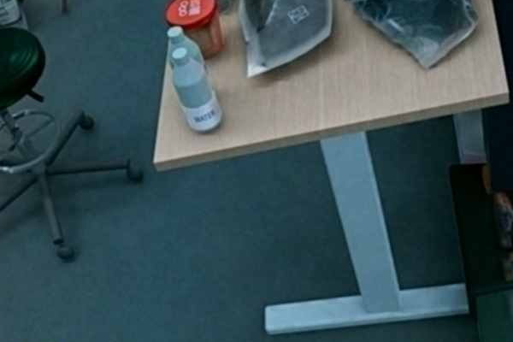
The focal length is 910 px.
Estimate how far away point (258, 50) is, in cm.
167.9
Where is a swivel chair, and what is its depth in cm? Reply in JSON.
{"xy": [12, 56], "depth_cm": 234.5}
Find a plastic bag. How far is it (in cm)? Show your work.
Pixel: (293, 20)
Edge pixels: (239, 17), (331, 3)
Apparent span = sqrt((331 - 239)^2 + (17 - 3)^2) = 93 px
True span: about 17.8 cm
Distance = focal length * true span / apparent span = 910 * 17.8 / 93 = 174.2 cm
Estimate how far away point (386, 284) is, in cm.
200.8
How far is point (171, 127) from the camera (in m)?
1.679
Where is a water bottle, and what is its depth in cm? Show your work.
Pixel: (189, 75)
Edge pixels: (180, 101), (212, 88)
Apparent span = sqrt((212 - 180)^2 + (101 - 88)^2) = 35 px
True span: about 6.0 cm
Distance = focal length * true span / apparent span = 910 * 6.0 / 35 = 156.0 cm
